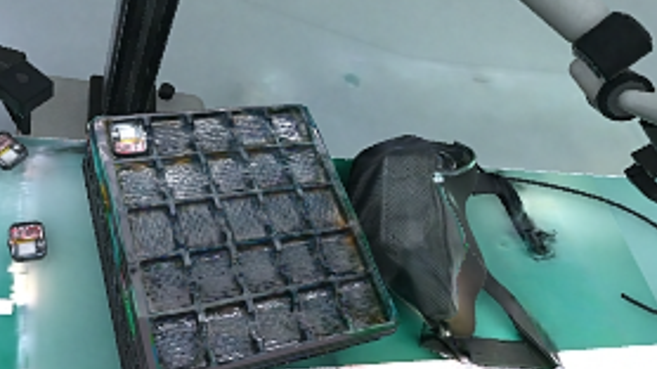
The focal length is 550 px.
Determine the additional camera distance of the spot at [414, 211] over the spot at [15, 143]. Answer in a sentence.

The spot at [414, 211] is farther by 0.127 meters.

Camera distance of the black pocket tray at pixel [272, 240]? Answer in a sentence.

The black pocket tray at pixel [272, 240] sits about 0.565 meters away.

Is the spot at [270, 162] set back farther from the camera than the dark grey bag at pixel [433, 176]? Yes or no?

No

